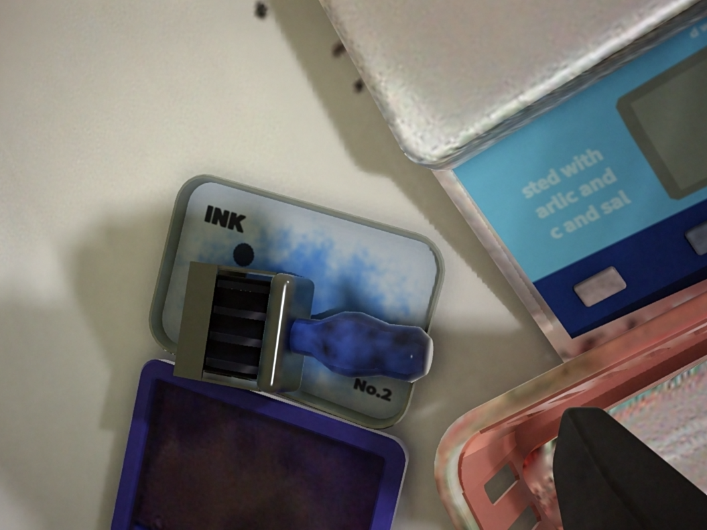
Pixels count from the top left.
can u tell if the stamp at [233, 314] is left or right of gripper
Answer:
left
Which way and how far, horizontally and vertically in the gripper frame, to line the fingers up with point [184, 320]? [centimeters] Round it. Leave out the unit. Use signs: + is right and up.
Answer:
-3, -11
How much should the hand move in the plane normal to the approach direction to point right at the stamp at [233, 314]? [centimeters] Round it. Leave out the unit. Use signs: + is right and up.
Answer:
-2, -10
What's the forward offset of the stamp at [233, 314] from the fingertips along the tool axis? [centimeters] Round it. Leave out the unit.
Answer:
18
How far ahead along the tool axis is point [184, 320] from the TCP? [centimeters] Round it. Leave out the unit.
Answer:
18
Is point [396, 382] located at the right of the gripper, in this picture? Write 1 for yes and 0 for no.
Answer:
1
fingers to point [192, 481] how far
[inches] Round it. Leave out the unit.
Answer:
10
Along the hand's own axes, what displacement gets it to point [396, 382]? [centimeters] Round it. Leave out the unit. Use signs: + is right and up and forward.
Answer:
4, -13, 17
